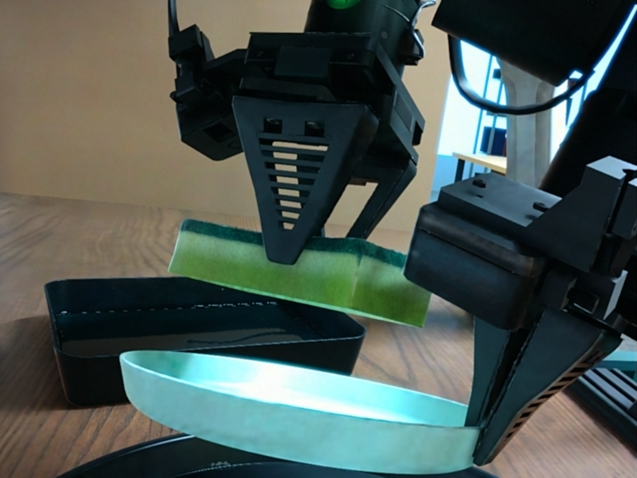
Question: From the pale green plate at (199, 394), how far is the green sponge at (242, 252) (mm)? Tell me briefly.
Answer: About 81 mm, straight-line.

Question: How far apart, point to point, are the surface at (623, 251) and the surface at (222, 182) (mm)? Tell me briefly.
Answer: approx 1073 mm

Question: Tell me whether the green sponge at (242, 252) is closer to the camera than the pale green plate at (199, 394). Answer yes or no.
Answer: no

Question: How much more depth does the surface at (56, 295) have than the surface at (623, 251) (mm)? Tell me briefly.
Answer: About 435 mm further away.

